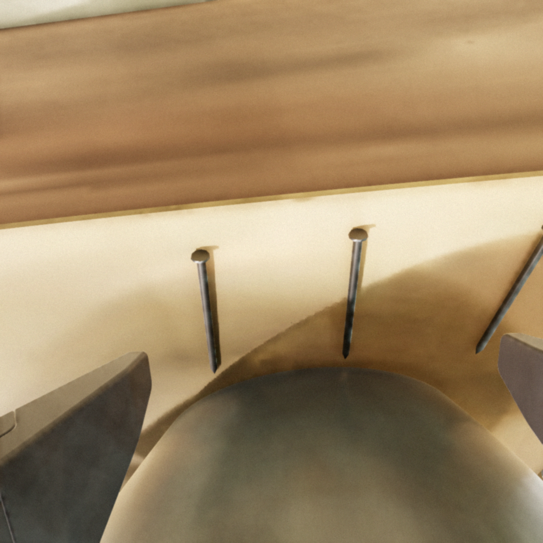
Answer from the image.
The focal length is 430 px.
Q: Check: the spot at pixel (62, 141) nearer than 0.3 m to camera? (Y/N)
A: Y
Q: Is it the case that the spot at pixel (490, 341) is closer to the camera than the spot at pixel (216, 200)? (Y/N)
A: N
Q: How far back is the spot at pixel (72, 197) relative to the spot at pixel (532, 392), as seen by the camera?
A: The extra depth of the spot at pixel (72, 197) over the spot at pixel (532, 392) is 0.073 m.
Q: Does the spot at pixel (86, 251) or the spot at pixel (192, 416) sit farther from the camera?
A: For the spot at pixel (86, 251) versus the spot at pixel (192, 416), the deeper object is the spot at pixel (192, 416).
Q: Estimate, in the real 3D scene, the distance from the spot at pixel (62, 141) to the spot at pixel (216, 200).
A: The spot at pixel (62, 141) and the spot at pixel (216, 200) are 0.086 m apart.
